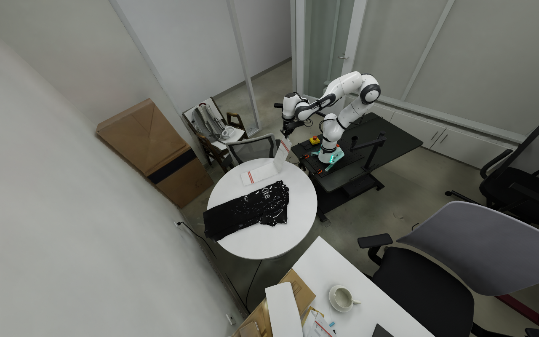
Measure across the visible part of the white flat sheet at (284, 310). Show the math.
Real span: about 15.0 cm
Edge pixels: (269, 314), (297, 308)
Span in the image = sqrt((297 - 269)^2 + (314 - 308)^2) = 29 px
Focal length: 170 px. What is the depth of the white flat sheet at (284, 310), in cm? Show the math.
Depth = focal length * real span / span in the image = 170 * 15.0 / 29 = 87.9 cm
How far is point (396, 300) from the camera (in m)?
1.11
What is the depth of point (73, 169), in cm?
79.8
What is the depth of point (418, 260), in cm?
122.8
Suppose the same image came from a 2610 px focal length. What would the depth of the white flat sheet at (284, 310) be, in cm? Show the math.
Depth = focal length * real span / span in the image = 2610 * 15.0 / 29 = 1350.0 cm
